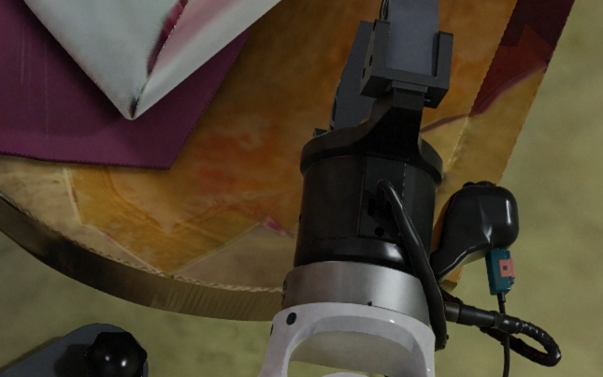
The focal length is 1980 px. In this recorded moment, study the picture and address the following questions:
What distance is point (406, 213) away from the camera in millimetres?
968

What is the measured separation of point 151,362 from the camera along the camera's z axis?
210.1cm

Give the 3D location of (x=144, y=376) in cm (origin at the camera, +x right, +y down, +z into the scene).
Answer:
(-16.2, 19.4, 204.3)

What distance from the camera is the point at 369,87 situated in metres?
0.969

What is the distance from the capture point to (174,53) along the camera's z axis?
120.4 centimetres

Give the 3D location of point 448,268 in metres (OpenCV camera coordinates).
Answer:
(0.074, 0.040, 0.998)

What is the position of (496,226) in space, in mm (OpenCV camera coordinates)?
(100, 20, 1010)

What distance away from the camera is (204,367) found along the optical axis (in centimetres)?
211.1

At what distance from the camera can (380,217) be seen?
98.3 cm

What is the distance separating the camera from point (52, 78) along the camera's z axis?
129.5cm

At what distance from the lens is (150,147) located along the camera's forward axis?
50.86 inches

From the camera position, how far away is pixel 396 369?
99.6cm
